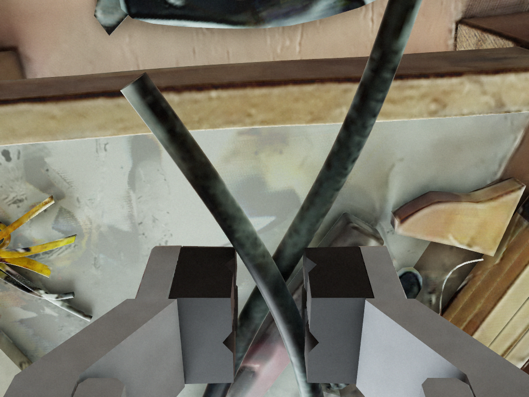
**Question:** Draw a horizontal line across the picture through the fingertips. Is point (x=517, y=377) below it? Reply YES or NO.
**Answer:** YES.

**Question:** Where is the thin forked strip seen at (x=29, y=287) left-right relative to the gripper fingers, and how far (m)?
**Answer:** 0.163 metres to the left.

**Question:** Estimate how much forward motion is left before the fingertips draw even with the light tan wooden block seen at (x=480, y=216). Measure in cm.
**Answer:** About 22.7 centimetres.

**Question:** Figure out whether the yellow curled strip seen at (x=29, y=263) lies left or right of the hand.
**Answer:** Left.

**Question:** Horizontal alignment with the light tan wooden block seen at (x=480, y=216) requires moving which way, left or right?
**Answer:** Right.

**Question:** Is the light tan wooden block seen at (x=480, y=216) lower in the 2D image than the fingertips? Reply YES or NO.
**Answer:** NO.

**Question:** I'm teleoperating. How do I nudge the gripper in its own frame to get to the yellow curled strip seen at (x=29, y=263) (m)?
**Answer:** 0.156 metres to the left, then 0.144 metres down, then 0.213 metres forward.

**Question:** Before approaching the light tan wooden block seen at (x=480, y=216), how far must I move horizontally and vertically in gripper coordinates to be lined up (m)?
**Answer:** 0.141 metres to the right, then 0.116 metres down.

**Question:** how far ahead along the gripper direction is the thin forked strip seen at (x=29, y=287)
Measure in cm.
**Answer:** About 21.8 centimetres.

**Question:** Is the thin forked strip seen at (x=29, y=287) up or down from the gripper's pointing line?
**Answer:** Down.

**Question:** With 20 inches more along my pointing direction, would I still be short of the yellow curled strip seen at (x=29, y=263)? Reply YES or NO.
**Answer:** NO.

